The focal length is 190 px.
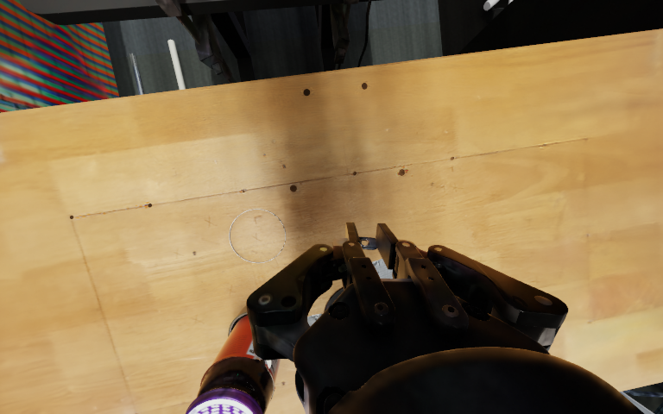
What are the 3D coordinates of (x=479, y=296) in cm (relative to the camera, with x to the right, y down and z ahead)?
(7.5, 4.5, 9.8)

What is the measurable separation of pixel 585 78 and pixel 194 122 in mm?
568

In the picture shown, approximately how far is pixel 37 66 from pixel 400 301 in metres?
1.245

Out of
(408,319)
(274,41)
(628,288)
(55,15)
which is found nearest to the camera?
(408,319)

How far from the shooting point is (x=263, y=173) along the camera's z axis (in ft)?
0.892

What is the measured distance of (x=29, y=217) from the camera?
25.8cm

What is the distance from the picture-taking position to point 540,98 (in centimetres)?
28.7

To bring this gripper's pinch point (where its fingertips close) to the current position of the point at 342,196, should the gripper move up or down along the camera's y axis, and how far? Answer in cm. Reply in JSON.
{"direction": "up", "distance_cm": 3.9}

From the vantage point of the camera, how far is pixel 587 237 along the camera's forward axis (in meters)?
0.313

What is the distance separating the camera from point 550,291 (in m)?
0.317

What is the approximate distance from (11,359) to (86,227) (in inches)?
8.70

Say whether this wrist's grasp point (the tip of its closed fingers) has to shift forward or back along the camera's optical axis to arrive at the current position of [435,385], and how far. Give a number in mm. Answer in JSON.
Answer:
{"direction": "back", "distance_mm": 139}

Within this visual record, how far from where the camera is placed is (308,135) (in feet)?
0.890

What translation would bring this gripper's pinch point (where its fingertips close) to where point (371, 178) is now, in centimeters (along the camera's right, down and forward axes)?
(2.9, -6.5, 11.0)

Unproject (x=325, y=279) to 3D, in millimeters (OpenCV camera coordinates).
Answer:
(-3, 45, 120)

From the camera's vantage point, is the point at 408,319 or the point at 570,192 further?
the point at 570,192

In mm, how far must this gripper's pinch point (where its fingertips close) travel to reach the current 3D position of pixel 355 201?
116

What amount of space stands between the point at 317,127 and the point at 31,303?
46.4cm

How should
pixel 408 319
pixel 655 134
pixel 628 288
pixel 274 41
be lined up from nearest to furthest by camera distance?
pixel 408 319, pixel 655 134, pixel 628 288, pixel 274 41

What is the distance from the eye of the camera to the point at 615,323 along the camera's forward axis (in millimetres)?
331

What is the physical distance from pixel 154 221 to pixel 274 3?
1.147 ft

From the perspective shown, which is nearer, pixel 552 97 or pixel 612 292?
pixel 552 97

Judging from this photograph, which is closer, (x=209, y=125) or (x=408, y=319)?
(x=408, y=319)

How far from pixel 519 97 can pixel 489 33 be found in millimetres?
568

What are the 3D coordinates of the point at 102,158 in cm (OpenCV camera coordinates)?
(-30.3, -6.5, 25.7)

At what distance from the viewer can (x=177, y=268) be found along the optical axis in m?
0.276

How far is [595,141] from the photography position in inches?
11.77
